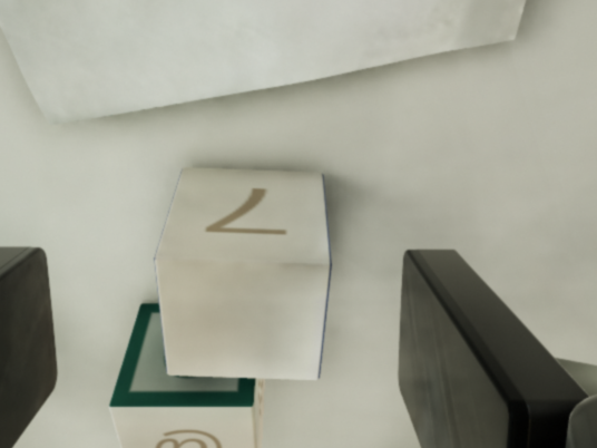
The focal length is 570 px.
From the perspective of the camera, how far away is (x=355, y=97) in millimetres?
111

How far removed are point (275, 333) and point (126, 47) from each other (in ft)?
0.192

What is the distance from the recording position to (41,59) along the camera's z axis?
0.101 m

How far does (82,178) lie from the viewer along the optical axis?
12.2 centimetres

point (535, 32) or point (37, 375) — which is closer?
point (37, 375)

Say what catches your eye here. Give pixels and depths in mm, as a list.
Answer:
- toy cube (218, 231): 102 mm

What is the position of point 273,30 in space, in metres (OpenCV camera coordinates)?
(-0.004, -0.034, 0.098)

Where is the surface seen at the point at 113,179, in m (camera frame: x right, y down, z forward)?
(-0.040, -0.010, 0.122)

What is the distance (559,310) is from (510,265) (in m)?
0.021

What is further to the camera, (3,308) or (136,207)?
(136,207)

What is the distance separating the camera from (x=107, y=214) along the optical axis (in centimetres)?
12.7

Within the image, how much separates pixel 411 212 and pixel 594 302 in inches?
2.18

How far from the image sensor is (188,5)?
0.095 meters

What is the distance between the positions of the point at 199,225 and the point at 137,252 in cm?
3.7

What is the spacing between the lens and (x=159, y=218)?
12.8cm

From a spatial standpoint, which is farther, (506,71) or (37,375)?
(506,71)

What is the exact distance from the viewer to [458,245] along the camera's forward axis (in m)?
0.134

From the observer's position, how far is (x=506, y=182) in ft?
0.405
